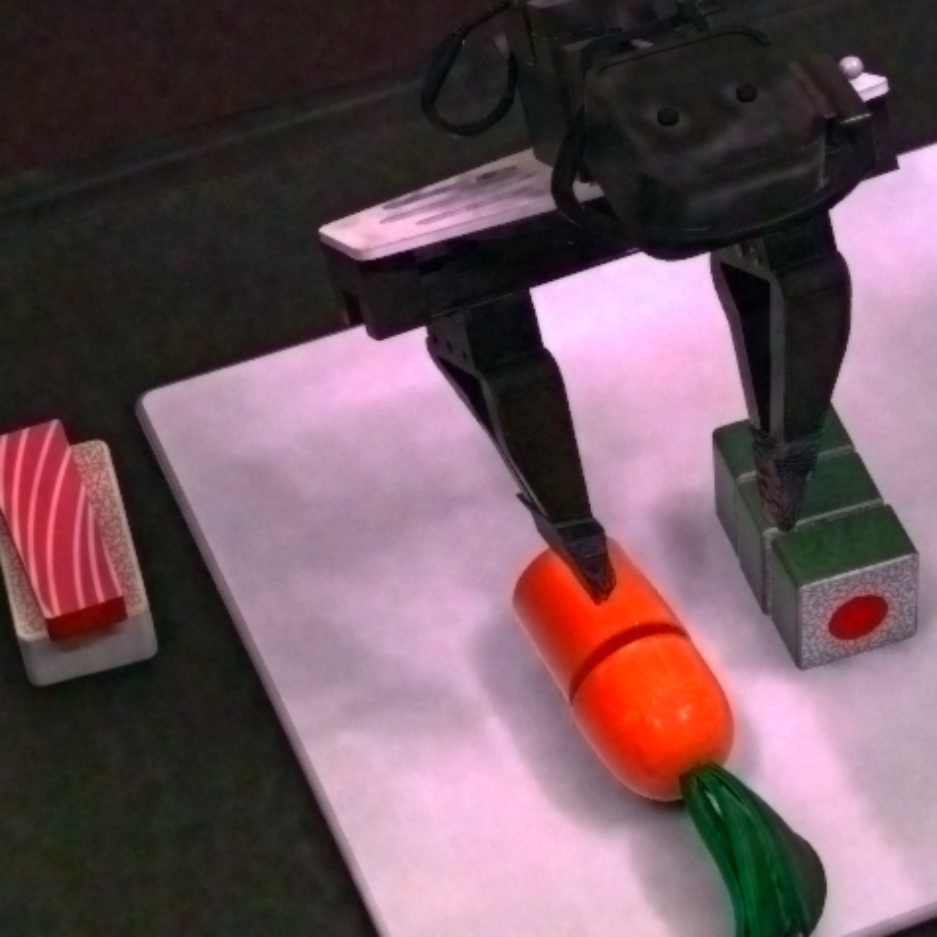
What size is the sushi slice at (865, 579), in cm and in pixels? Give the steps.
Physical span ≈ 4.6 cm
Opposite edges: (772, 608), (919, 564)
Apparent span = √((919 − 772)² + (608 − 564)²) = 153 px
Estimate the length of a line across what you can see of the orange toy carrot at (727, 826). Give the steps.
Physical span ≈ 8.9 cm
Opposite edges: (614, 651), (791, 924)
Apparent span = √((791 − 614)² + (924 − 651)²) = 325 px
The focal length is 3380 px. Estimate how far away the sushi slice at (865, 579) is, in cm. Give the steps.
Depth = focal length × physical span ÷ apparent span = 3380 × 4.6 ÷ 153 = 101.6 cm
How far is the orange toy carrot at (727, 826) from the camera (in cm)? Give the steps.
Depth = focal length × physical span ÷ apparent span = 3380 × 8.9 ÷ 325 = 92.6 cm
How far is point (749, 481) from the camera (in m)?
0.966
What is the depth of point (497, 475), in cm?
102.5
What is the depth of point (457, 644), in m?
0.982
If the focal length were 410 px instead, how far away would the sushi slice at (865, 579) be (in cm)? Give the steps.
Depth = focal length × physical span ÷ apparent span = 410 × 4.6 ÷ 153 = 12.3 cm
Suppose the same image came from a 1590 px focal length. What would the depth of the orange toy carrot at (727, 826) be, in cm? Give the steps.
Depth = focal length × physical span ÷ apparent span = 1590 × 8.9 ÷ 325 = 43.5 cm
